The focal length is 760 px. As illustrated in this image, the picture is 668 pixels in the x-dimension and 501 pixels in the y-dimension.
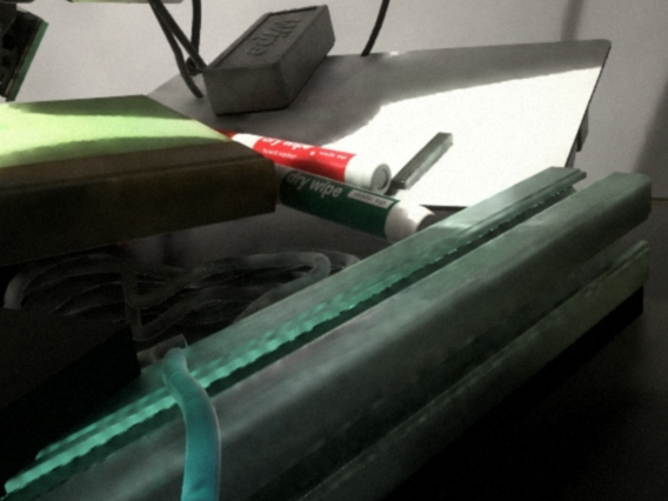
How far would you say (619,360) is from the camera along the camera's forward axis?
0.807ft

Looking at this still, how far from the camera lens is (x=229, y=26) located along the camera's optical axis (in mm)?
750

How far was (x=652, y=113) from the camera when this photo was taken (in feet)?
1.972

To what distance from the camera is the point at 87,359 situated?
150mm

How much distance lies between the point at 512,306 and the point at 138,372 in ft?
0.328

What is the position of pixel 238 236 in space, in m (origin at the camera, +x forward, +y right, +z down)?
(0.411, -0.052, -0.007)

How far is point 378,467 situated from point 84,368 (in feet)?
0.227

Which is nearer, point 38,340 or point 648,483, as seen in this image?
point 38,340

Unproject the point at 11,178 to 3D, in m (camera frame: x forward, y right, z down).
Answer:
(0.276, -0.119, -0.027)

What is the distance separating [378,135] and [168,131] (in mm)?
106

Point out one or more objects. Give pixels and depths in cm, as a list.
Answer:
- dark thin bar [415, 162]: 34.1 cm
- grey duster [274, 62]: 43.3 cm
- green book [141, 167]: 29.8 cm

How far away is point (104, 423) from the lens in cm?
14.9

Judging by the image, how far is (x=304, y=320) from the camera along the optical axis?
18.3 centimetres

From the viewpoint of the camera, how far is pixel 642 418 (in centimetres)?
21.5

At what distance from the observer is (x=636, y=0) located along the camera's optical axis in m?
0.577

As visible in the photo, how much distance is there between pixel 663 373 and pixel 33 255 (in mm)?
216

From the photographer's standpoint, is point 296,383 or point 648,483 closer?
point 296,383

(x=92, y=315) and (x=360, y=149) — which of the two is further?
(x=360, y=149)
